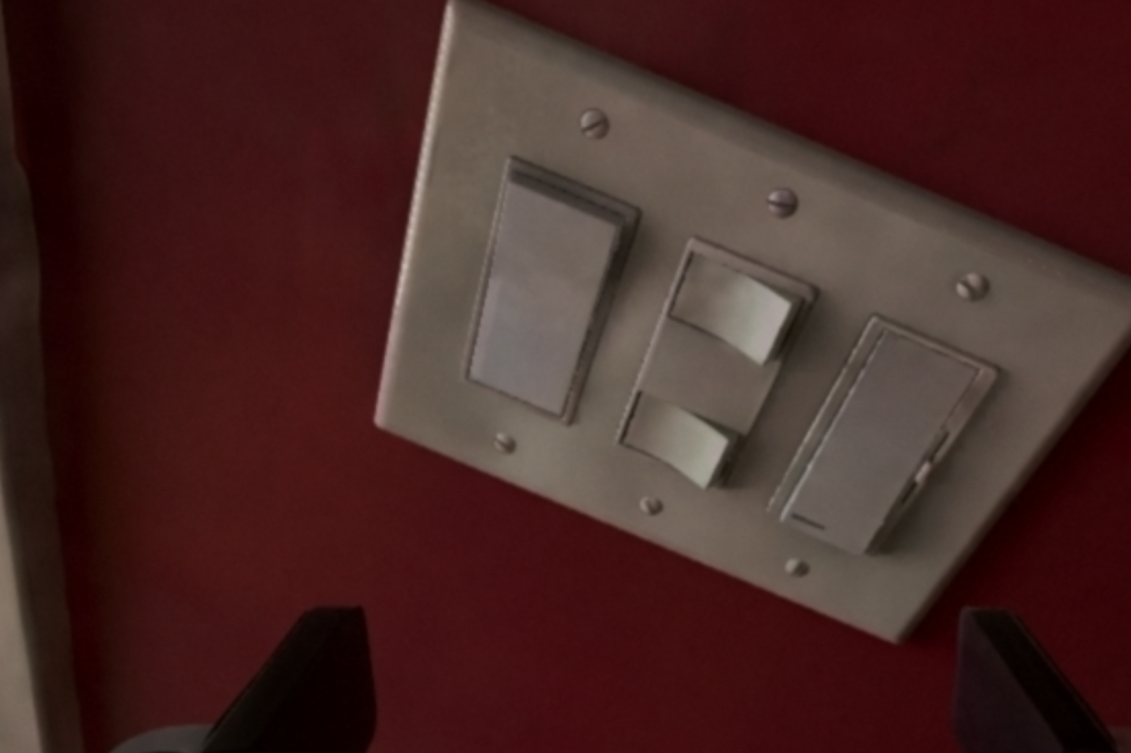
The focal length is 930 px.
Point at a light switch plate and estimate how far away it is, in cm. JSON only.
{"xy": [796, 209], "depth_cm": 20.8}
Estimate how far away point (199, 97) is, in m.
0.23
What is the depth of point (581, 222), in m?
0.21
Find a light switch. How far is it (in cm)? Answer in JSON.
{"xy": [729, 303], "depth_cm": 22.4}
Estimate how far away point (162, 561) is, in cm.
34.4
